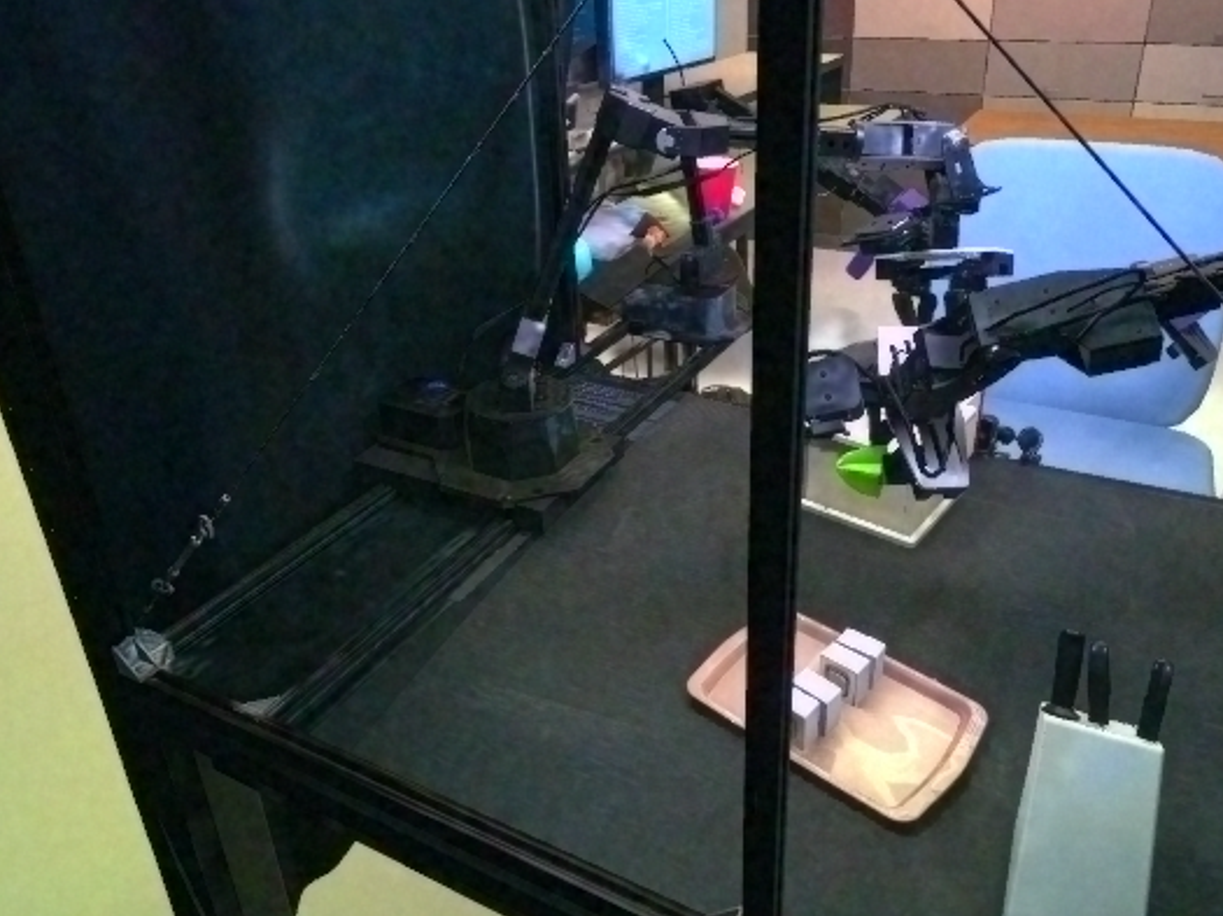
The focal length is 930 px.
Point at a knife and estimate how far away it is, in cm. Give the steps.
Pixel: (1163, 684)
Edges: (1144, 738), (1166, 659)
Size in the image = sqrt((1166 - 1144)^2 + (738 - 659)^2) = 82 px
Real size: about 5.0 cm
Depth = focal length * real size / size in the image = 930 * 5.0 / 82 = 56.7 cm
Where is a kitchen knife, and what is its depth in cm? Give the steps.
Pixel: (1096, 693)
Edges: (1099, 641), (1099, 724)
Size in the image = 724 - 641 = 83 px
Real size: about 5.1 cm
Depth = focal length * real size / size in the image = 930 * 5.1 / 83 = 57.1 cm
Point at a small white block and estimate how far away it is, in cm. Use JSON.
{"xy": [844, 672], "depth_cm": 77.5}
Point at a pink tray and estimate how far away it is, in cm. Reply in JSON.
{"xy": [914, 742], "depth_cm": 74.7}
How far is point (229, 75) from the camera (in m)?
0.833
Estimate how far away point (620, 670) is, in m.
0.833
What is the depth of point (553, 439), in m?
1.043
